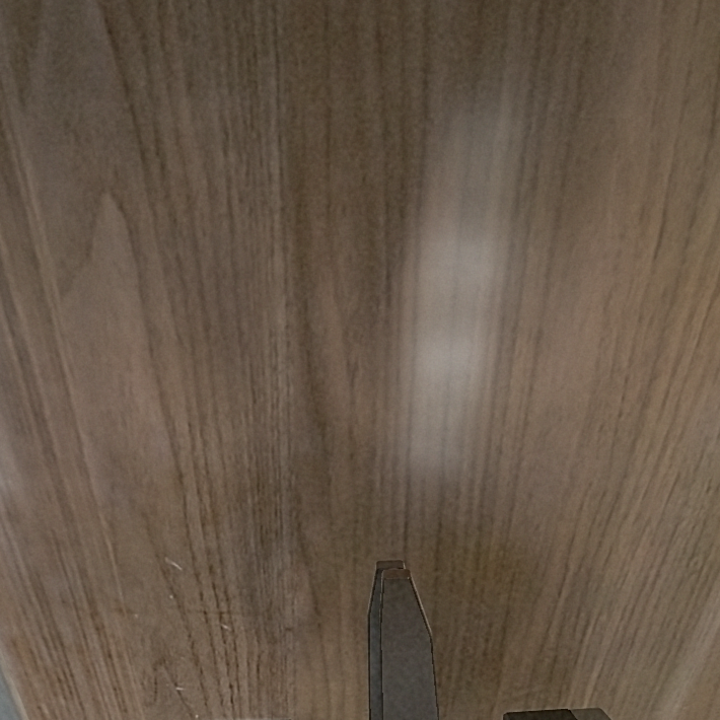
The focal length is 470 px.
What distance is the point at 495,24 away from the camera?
141 mm

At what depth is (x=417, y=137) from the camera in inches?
5.91

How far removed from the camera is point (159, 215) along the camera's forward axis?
15.7 cm

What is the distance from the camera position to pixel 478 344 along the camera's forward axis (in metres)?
0.171

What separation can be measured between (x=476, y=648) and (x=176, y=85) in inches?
10.18

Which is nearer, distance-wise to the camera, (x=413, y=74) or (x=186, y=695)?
(x=413, y=74)

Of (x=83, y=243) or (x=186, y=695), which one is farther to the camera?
(x=186, y=695)

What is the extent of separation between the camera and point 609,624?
0.706 feet

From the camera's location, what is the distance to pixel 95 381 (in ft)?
0.577

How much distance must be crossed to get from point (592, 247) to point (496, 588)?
0.150 metres

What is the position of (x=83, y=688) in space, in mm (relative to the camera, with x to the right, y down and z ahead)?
(-143, 170, 231)

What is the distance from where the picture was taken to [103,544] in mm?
201

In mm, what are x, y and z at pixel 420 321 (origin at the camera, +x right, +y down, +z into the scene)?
(21, -13, 168)

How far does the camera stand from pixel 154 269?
0.534 ft

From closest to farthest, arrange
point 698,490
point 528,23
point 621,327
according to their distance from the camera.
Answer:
point 528,23 < point 621,327 < point 698,490

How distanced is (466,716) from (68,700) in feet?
0.690

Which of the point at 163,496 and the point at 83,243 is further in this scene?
the point at 163,496

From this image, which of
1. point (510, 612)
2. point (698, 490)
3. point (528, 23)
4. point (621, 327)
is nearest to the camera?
point (528, 23)

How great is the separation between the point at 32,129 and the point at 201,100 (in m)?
0.053

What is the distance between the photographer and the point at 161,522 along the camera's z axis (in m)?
0.197

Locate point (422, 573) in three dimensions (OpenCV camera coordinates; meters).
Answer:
(0.028, 0.096, 0.206)

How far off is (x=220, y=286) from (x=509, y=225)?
9.9 centimetres

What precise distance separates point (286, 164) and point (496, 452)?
12.9 centimetres
